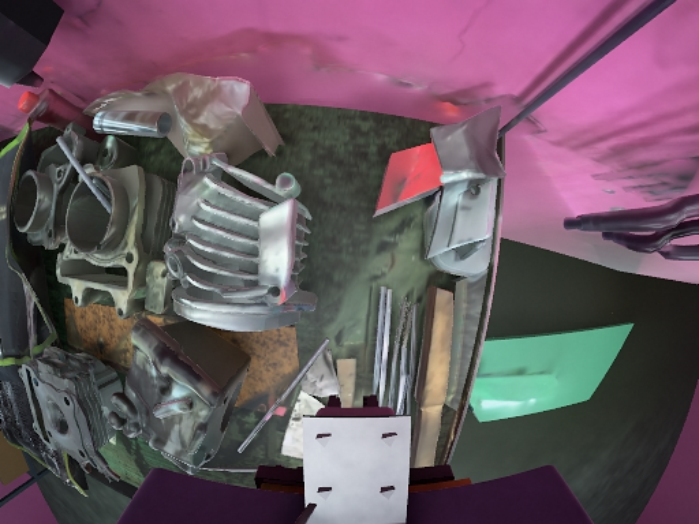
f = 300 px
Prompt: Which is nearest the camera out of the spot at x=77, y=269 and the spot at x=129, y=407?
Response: The spot at x=129, y=407

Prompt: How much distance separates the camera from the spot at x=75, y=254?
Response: 19.2cm

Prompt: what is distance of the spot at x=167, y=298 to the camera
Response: 21.5cm

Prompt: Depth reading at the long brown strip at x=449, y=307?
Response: 23.4cm

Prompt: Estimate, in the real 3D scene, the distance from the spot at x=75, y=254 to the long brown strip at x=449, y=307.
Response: 33.1cm

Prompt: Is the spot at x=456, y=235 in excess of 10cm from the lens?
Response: Yes

